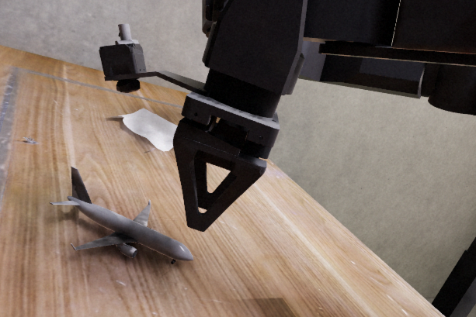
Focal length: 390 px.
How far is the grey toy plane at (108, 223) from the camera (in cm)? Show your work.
Physical size ≈ 13.9 cm
Opposite edges: (58, 201), (192, 260)
Apparent size = √((192 − 58)² + (260 − 201)²) = 146 px
Depth = focal length × physical size / apparent size = 390 × 13.9 / 146 = 37.1 cm
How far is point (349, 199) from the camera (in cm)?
174.9
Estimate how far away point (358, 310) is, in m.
0.41
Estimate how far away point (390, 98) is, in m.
1.58
